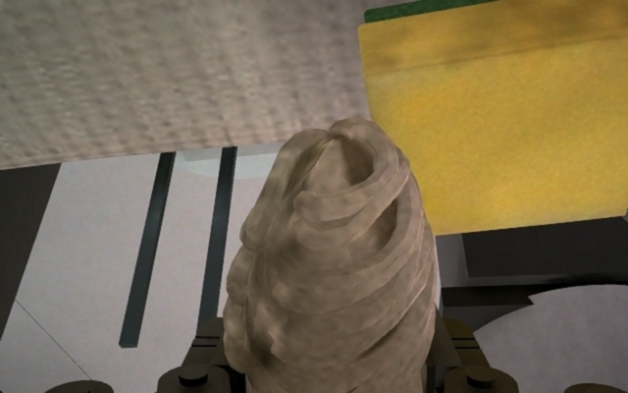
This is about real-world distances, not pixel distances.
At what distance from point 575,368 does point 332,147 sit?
0.307 meters

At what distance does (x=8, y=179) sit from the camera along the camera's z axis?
0.571 m

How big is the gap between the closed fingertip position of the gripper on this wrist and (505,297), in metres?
0.255

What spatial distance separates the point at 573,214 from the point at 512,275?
0.617 ft

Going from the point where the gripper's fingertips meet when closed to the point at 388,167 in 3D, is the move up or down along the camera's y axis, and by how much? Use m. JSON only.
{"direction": "up", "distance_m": 0.039}

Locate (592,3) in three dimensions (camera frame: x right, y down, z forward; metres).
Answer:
(0.067, -0.046, 0.160)

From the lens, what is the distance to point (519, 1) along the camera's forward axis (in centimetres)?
16.6

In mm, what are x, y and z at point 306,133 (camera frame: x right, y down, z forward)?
(-1, -10, 110)

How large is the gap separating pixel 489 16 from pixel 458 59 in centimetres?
1.7

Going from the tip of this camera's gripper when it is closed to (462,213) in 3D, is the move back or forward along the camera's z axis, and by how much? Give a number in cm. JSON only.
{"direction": "forward", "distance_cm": 4.8}

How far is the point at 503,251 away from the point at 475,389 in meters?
0.294

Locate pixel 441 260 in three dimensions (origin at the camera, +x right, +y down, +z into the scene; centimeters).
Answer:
(10.1, 5.1, 53.2)

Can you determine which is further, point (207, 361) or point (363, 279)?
point (207, 361)

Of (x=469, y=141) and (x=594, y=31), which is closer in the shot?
(x=594, y=31)

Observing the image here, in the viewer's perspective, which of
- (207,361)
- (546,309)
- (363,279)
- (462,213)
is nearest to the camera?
(363,279)

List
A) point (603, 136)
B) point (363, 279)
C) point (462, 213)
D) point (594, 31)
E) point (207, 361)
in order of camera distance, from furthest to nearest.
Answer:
point (462, 213)
point (603, 136)
point (594, 31)
point (207, 361)
point (363, 279)

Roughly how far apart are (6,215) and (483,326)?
15.81 inches

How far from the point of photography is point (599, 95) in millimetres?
163

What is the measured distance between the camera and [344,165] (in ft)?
0.326

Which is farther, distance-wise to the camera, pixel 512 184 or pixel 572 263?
pixel 572 263

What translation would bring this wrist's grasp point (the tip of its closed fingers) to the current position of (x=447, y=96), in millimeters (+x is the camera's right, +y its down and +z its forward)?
(28, -59, 11)

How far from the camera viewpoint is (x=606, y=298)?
0.369m

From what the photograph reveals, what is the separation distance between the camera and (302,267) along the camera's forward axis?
99mm

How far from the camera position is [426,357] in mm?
123

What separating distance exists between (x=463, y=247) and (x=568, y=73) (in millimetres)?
249

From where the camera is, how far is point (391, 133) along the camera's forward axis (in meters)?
0.174

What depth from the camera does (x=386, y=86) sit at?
0.530 feet
